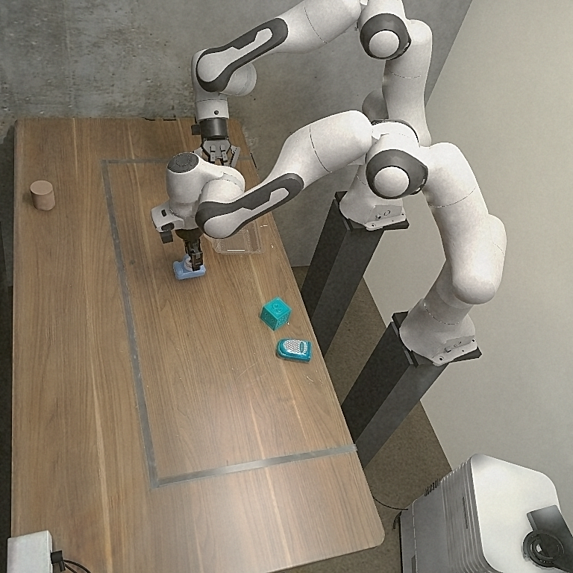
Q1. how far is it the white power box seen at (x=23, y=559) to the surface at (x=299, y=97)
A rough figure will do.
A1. 1.6 meters

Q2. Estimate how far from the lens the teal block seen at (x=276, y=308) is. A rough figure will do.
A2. 1.5 meters

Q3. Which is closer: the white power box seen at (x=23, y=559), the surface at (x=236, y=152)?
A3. The white power box seen at (x=23, y=559)

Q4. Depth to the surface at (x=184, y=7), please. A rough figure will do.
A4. 1.7 meters

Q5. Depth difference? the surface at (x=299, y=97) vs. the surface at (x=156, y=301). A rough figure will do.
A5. 0.6 meters

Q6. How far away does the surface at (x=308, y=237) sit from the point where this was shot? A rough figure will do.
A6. 2.7 meters

